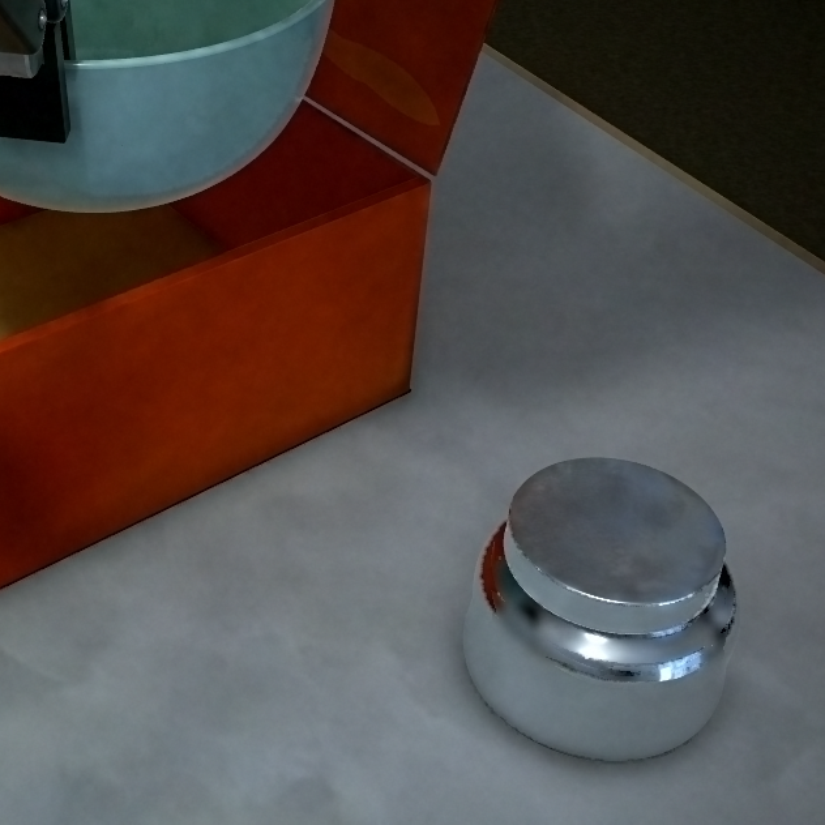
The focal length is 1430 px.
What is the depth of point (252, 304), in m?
0.492
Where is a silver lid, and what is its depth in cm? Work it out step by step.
Position in the image: (612, 575)
Edges: (508, 519), (720, 572)
Size in pixels = √((720 - 508)² + (572 - 519)²) = 219 px
Real size ≈ 6.2 cm
Depth = focal length · real size / size in pixels = 1430 · 6.2 / 219 = 40.5 cm
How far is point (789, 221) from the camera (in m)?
2.073
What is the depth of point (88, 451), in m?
0.484
